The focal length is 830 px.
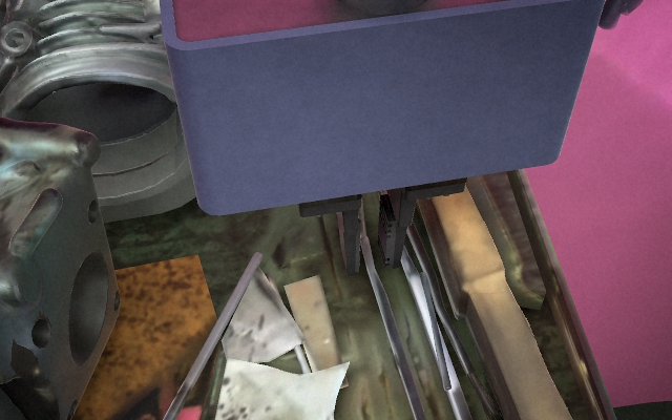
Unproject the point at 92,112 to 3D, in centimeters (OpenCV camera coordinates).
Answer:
(-11.8, -4.7, 40.2)

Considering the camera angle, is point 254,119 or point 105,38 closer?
point 254,119

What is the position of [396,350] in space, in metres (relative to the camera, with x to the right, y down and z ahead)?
(0.027, 0.063, 0.372)

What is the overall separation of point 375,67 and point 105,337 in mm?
171

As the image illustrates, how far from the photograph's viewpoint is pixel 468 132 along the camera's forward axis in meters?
0.313

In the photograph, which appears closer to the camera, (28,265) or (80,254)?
(28,265)

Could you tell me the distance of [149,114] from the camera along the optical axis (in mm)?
411

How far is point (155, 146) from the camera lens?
410mm

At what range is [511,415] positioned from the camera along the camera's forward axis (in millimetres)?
340

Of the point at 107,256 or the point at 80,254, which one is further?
the point at 107,256

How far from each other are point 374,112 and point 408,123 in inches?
0.61

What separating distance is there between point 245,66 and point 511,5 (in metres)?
0.090

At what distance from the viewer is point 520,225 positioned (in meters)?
0.394

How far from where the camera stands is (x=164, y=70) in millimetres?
355

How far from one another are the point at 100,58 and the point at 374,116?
12.5 cm

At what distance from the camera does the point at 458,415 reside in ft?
1.152

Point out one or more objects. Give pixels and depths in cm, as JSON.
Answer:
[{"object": "tan card", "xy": [313, 301], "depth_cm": 39.1}, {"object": "grey paper", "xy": [255, 328], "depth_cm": 38.2}, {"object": "dark grey rod", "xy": [402, 364], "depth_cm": 36.7}]

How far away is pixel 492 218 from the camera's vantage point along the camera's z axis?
15.73 inches
